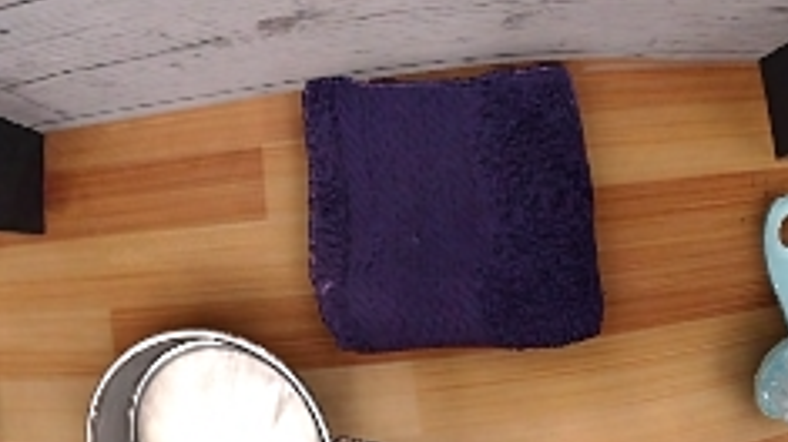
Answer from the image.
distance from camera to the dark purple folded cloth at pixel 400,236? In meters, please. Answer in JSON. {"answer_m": 0.235}
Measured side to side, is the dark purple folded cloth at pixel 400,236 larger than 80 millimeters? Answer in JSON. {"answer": true}
